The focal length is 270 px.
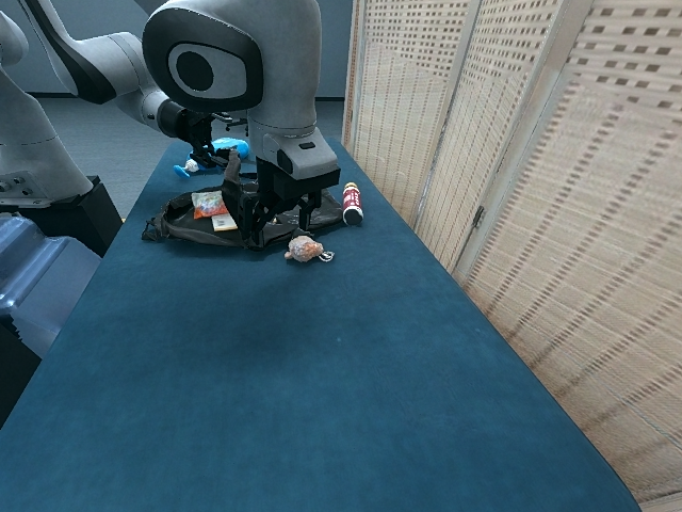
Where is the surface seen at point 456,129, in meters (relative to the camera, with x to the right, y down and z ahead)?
(0.316, -0.345, 0.750)

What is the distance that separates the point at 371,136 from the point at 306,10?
2.970ft

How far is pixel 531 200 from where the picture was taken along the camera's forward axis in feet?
1.585

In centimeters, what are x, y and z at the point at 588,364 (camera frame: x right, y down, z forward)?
(46.6, 20.4, 51.7)

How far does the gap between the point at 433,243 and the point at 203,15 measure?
75.8 centimetres

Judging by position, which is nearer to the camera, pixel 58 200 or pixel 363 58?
pixel 58 200

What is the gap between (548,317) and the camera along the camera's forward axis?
539 millimetres

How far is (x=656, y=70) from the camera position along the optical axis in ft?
1.095

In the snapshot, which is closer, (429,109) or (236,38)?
(236,38)

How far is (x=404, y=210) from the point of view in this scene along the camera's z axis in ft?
3.614

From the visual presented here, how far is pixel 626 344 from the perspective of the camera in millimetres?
462

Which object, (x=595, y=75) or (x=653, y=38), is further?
(x=595, y=75)

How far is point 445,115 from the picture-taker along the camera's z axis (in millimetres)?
828

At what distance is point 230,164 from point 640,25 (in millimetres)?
621

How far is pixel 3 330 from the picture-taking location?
48.9cm

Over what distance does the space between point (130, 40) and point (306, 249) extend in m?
0.554

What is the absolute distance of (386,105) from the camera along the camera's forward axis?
1.007 m
